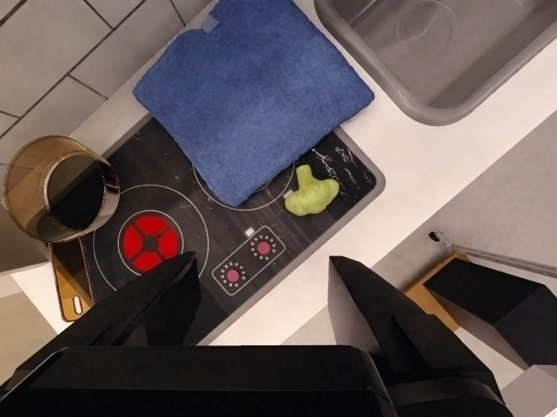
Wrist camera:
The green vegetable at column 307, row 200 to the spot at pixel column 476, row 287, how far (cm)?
76.1
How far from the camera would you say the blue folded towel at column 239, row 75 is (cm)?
16.1
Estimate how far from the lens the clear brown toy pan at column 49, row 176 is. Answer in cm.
18.1
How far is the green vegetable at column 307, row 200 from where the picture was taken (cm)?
14.7
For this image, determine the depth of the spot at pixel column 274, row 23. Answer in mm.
162
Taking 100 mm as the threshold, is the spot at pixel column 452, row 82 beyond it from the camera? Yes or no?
yes
